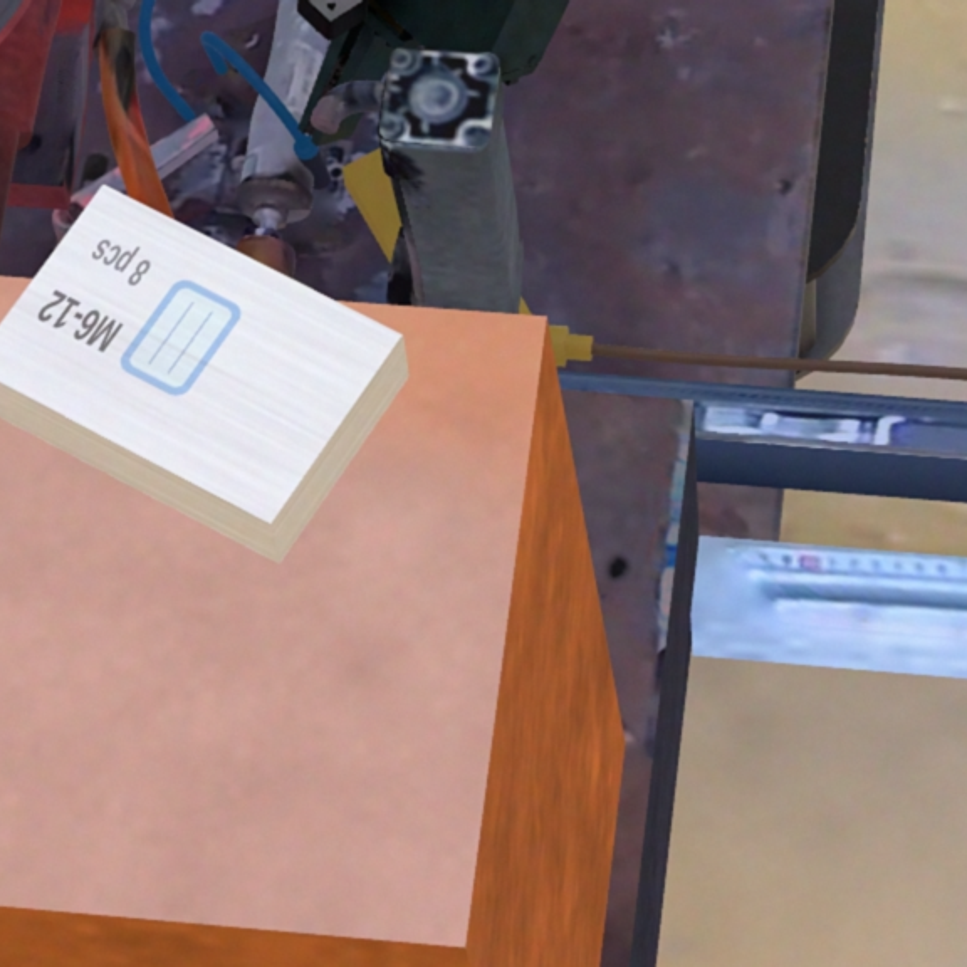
how long is the small box actually, not in the image
Roughly 0.4 feet.

Tell me if the small box would slide into a 0.2 feet opening without touching the sides. True or false?
False

I want to know how far the small box is from the camera.
Its depth is about 5.7 feet.

